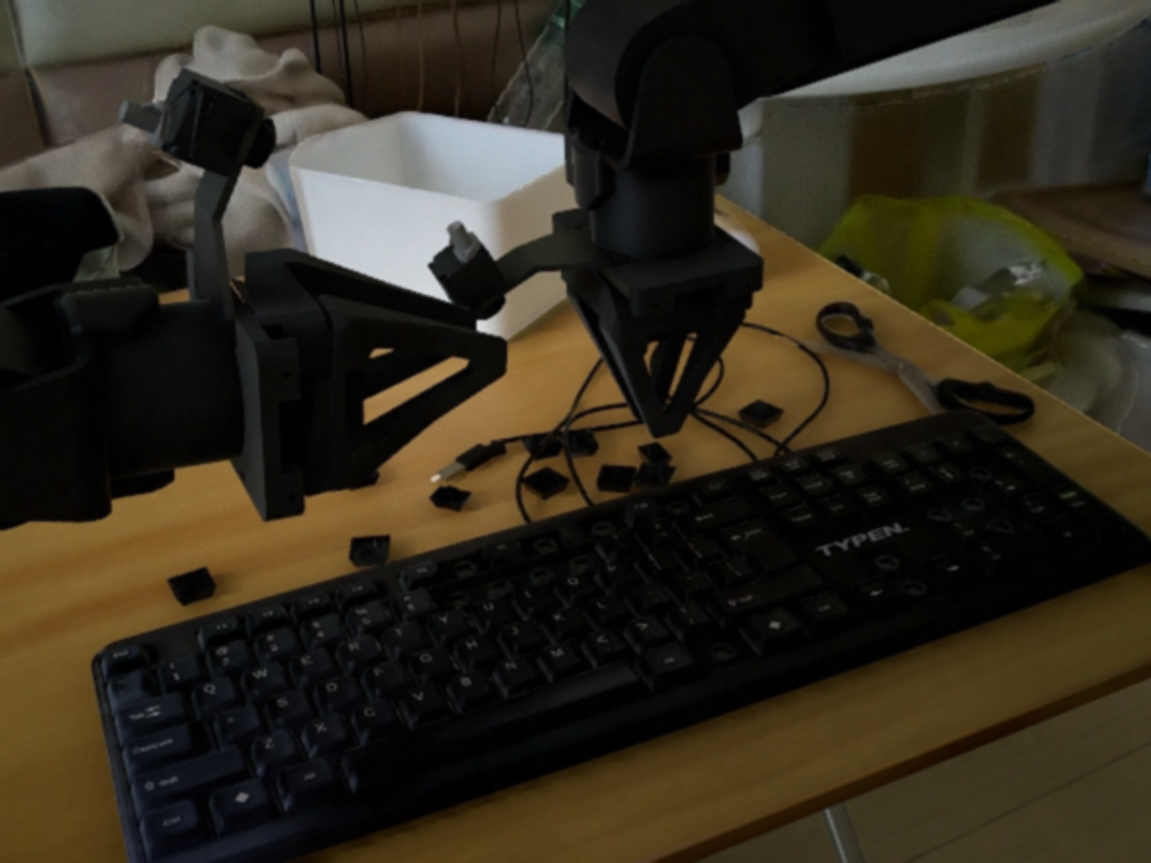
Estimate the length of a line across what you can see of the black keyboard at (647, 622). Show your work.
True span: about 42.8 cm
Edge pixels: (111, 776), (1095, 495)
Span in the image = sqrt((1095 - 111)^2 + (776 - 495)^2) = 1023 px
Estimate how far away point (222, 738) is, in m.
0.497
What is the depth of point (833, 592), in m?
0.558
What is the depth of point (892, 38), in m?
0.571
